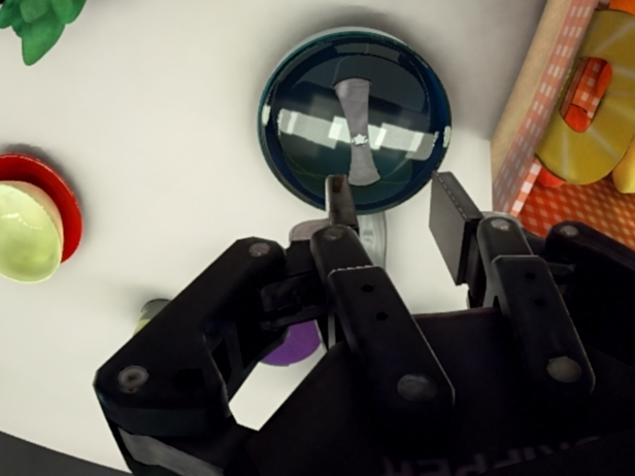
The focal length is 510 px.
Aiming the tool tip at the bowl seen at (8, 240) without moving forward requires 0.25 m to the left and 0.11 m down.
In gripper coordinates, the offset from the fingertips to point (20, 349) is 0.30 m to the left, 0.24 m down and 0.17 m forward.
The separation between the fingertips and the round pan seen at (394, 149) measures 0.12 m.
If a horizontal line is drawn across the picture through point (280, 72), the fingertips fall below it.
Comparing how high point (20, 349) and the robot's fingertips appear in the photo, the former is lower.
